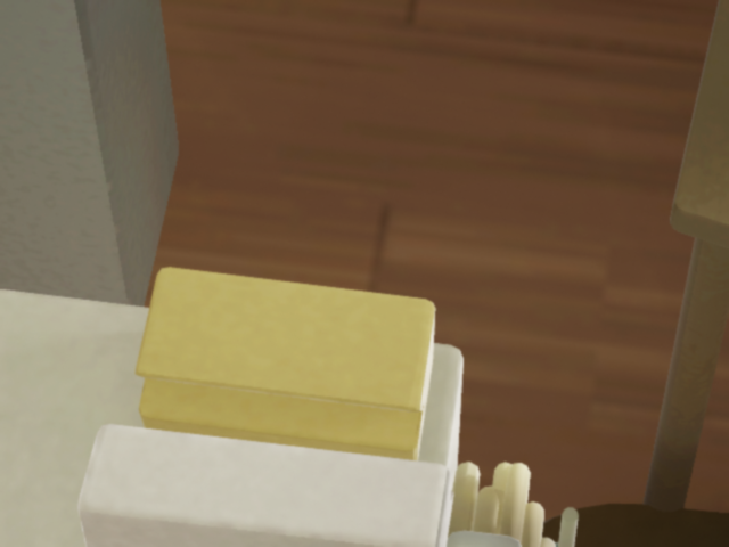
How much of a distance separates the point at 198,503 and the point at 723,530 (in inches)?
35.28

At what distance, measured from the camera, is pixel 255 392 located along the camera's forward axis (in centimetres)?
85.4

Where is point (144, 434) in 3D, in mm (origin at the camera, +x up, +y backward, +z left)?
(-54, -819, 74)

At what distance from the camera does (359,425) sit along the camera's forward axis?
86.0cm

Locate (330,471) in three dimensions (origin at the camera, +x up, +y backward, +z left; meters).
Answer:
(-0.066, -0.811, 0.011)

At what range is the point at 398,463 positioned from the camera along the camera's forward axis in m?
0.81

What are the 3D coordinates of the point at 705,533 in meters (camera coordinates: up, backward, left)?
(-0.175, -1.640, -0.229)

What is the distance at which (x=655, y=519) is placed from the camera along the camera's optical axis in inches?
64.88

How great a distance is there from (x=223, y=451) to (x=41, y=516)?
0.09 metres

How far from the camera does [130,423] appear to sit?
885mm

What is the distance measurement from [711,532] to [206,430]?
83.6 centimetres

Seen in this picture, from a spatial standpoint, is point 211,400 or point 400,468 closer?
point 400,468

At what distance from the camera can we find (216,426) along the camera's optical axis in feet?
2.83

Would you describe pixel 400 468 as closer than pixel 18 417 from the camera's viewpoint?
Yes

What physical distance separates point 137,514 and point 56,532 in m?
0.07

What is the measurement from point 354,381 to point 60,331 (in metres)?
0.13

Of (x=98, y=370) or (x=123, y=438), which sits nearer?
(x=123, y=438)

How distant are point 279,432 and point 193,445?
50 millimetres

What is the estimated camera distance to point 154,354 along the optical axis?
33.44 inches

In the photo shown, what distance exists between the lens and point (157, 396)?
0.87 metres

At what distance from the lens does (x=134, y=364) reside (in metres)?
0.90
